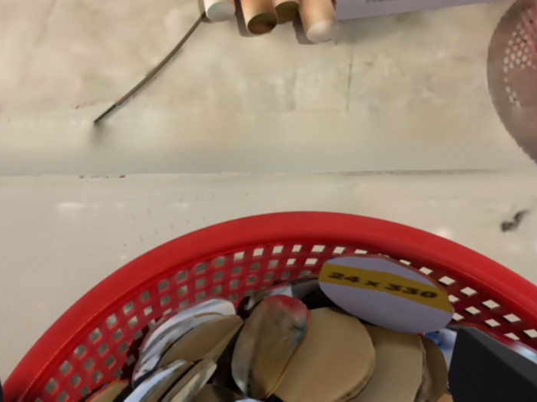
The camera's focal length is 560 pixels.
Quick one: lateral offset from the jaws to the red plastic basket at pixel (200, 242) (metres)? -> Left: 0.008 metres.
how far sideways is pixel (233, 325) from the tool tip
[metres] -> Right: 0.008 metres.
What's the distance from my viewpoint to the red plastic basket at pixel (200, 242) (metres)? -> 0.251 metres.
Pixel (188, 217) sits on which side of the fingers, left or right? -> Left.
Determine the left-right offset of pixel (317, 342) from the fingertips. [metres] -> Right: 0.045 metres.
Estimate depth: pixel (233, 325). [metres] -> 0.270 metres.
